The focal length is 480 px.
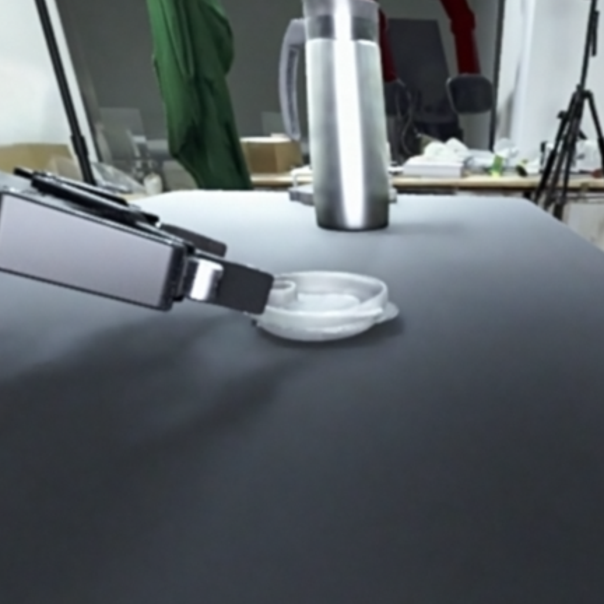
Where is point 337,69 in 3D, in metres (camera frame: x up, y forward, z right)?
(0.237, 0.572, 0.059)

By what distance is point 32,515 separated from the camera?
0.169 metres

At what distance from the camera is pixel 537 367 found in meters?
0.223

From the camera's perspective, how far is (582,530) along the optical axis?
0.117 m

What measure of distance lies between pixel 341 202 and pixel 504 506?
0.502 metres

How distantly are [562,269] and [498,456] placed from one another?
1.012ft

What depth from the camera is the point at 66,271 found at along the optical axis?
20.8cm

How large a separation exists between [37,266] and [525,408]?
0.627ft

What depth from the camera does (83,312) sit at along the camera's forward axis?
37.0 cm

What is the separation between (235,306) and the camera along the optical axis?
0.254m

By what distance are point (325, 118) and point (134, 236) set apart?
1.412 ft

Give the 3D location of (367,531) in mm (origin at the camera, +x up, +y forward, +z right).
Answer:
(-70, 134, 21)

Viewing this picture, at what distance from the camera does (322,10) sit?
1.854 ft

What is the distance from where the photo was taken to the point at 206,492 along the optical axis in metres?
0.166

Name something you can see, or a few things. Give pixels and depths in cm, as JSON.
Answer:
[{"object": "translucent round lid", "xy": [308, 305], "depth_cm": 31.3}, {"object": "silver thermos flask", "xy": [341, 46], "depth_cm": 56.6}]
